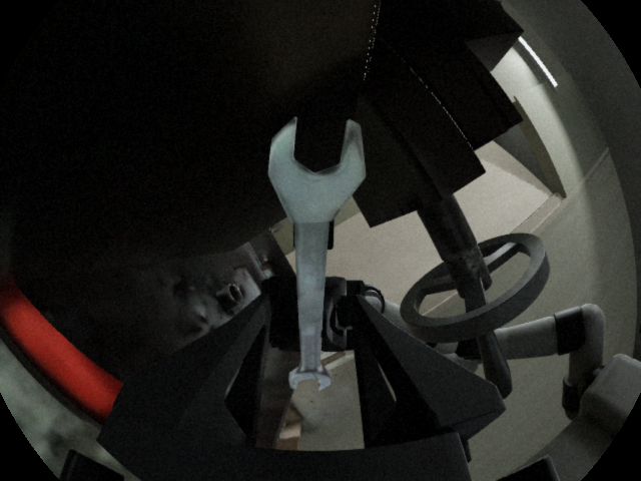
Distance between the surface at (419, 180) and the grey handwheel at (502, 312) please
I need it in cm. Format: JSON
Answer:
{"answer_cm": 9.2}
Okay, the small metal ring at (226, 296) versus the grey handwheel at (502, 312): which one's closer to the camera? Format: JSON
Answer:
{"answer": "grey handwheel"}
If you stretched a string from the small metal ring at (226, 296) straight to the silver open ended spanner at (318, 193), how long would it be? I need it in cm. Format: JSON
Answer:
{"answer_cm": 20.2}
Could you estimate how far the silver open ended spanner at (318, 193) is from the camera? I need it in cm. Format: JSON
Answer:
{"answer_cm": 10.5}
